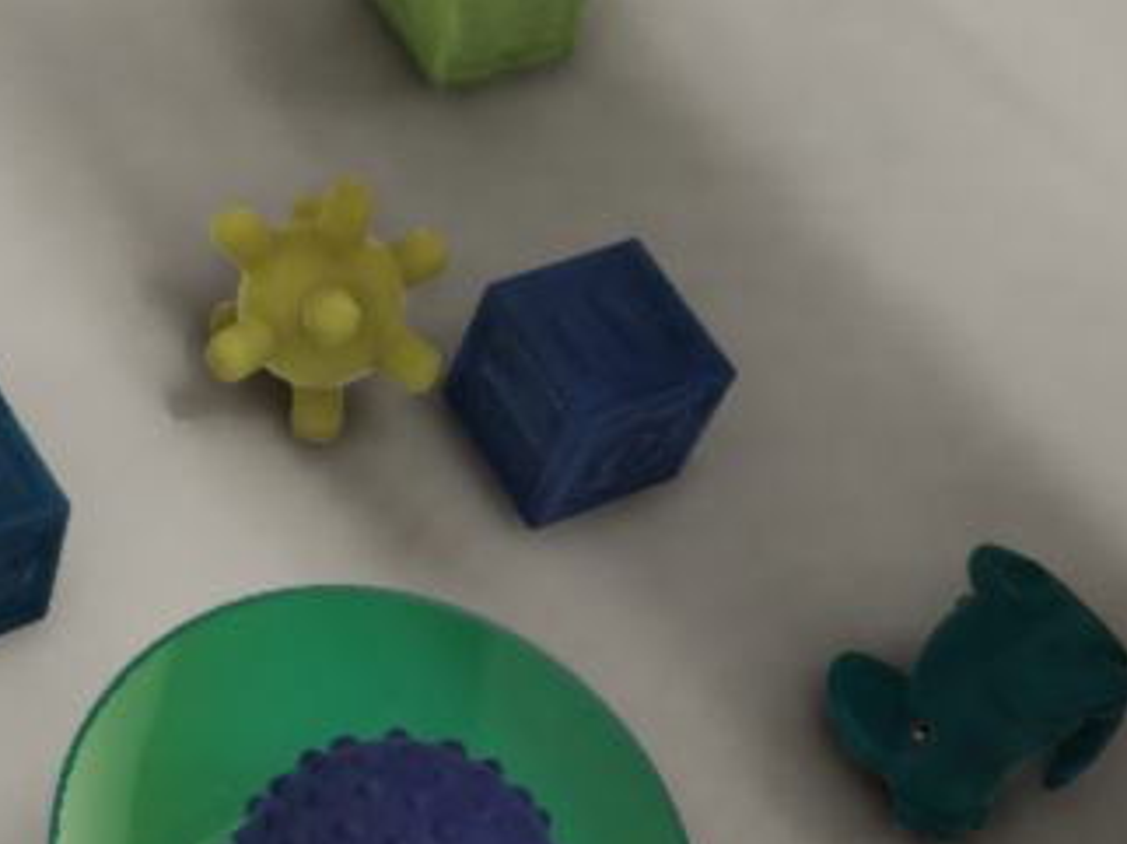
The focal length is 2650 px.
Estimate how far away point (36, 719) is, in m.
0.707
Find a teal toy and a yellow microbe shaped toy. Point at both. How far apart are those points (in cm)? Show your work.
Teal toy: at (1023, 656), depth: about 71.5 cm
Yellow microbe shaped toy: at (313, 302), depth: about 73.2 cm
Offset across the image: about 21.3 cm
Depth offset = 73.2 - 71.5 = 1.7 cm
Total distance = sqrt(offset across the image^2 + depth offset^2) = sqrt(21.3^2 + 1.7^2) = 21.4 cm
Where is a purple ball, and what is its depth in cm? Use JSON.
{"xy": [390, 842], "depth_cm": 60.3}
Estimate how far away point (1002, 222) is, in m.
0.883
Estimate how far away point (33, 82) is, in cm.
84.7
